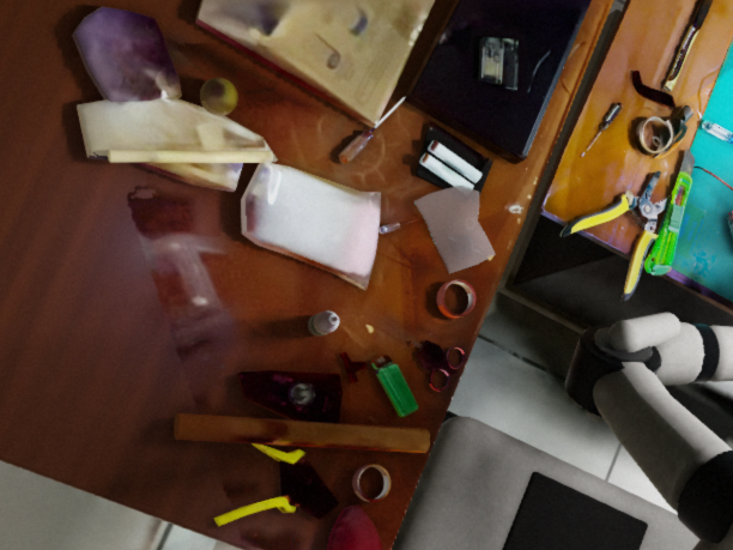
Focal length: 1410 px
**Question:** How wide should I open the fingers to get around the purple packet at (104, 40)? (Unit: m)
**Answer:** The purple packet at (104, 40) has a width of 0.09 m.

